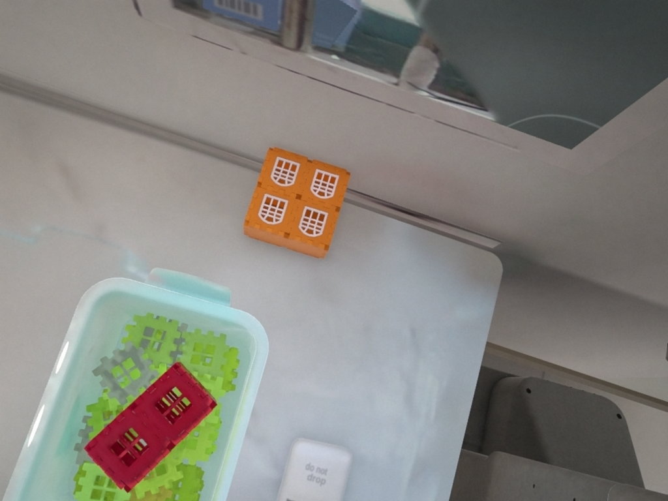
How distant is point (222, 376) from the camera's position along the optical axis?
60.7 centimetres

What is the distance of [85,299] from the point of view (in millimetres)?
526

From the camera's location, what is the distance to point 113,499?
1.871 ft

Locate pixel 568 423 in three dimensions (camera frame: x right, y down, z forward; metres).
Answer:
(0.419, 0.309, 1.025)

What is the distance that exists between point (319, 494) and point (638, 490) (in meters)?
0.34

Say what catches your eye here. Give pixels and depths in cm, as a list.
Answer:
- red toy block (123, 468): 47.7 cm
- green tile (162, 324): 60.7 cm

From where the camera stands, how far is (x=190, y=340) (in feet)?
2.00

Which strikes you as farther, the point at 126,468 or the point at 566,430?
the point at 566,430

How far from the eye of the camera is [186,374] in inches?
19.77

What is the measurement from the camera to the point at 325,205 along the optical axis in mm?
651

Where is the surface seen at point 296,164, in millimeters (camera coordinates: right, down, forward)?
(-43, -99, 659)

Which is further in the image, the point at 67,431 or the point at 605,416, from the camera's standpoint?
the point at 605,416

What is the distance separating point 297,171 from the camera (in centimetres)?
65.7

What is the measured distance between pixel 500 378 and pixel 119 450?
33.53 inches

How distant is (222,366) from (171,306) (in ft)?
0.35

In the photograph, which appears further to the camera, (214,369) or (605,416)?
(605,416)

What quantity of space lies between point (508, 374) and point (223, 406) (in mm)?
735

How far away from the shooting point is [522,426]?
3.370ft
